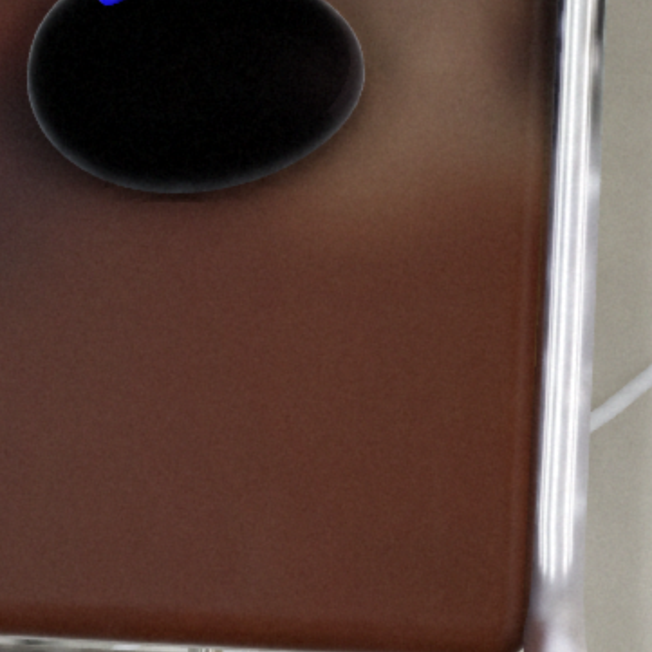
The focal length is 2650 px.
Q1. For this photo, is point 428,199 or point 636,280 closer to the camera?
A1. point 428,199

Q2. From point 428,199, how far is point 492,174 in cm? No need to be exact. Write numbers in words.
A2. two centimetres

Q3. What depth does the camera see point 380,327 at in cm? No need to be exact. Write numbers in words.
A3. eighty centimetres

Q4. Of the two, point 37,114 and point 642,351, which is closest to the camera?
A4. point 37,114

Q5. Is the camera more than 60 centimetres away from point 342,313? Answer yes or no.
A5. yes

